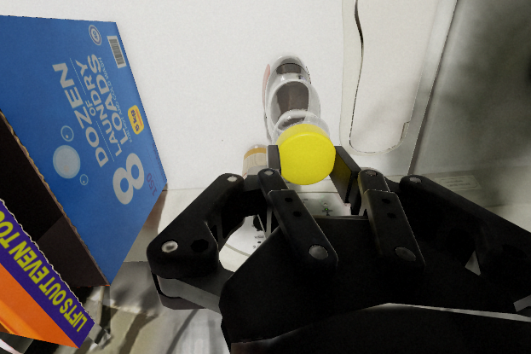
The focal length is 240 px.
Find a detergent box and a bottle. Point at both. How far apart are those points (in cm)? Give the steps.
Detergent box: pixel (10, 119), depth ≈ 19.5 cm
Bottle: pixel (303, 105), depth ≈ 20.6 cm
Difference in the image plane ≈ 23.7 cm
Depth difference = 20.6 - 19.5 = 1.1 cm
Total distance = sqrt(difference in the image plane^2 + depth difference^2) = sqrt(23.7^2 + 1.1^2) = 23.7 cm
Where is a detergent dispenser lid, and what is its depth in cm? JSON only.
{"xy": [389, 45], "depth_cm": 36.4}
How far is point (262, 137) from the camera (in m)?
0.454
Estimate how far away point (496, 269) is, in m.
0.078
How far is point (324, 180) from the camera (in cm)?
49.5
